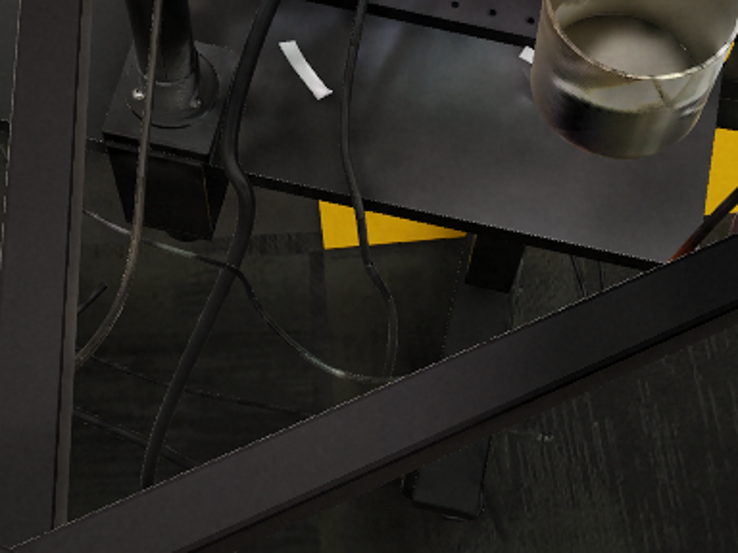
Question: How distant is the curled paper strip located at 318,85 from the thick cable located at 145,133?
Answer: Around 0.21 m

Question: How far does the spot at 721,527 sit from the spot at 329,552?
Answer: Around 0.45 m

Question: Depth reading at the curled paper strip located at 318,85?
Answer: Around 0.86 m

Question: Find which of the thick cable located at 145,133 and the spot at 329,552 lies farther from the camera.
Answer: The spot at 329,552

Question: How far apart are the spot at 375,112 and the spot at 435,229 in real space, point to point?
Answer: Around 0.80 m

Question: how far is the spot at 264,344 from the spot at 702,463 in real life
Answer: Around 0.53 m

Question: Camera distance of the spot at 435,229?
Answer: Around 1.65 m

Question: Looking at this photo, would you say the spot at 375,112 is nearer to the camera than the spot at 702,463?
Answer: Yes

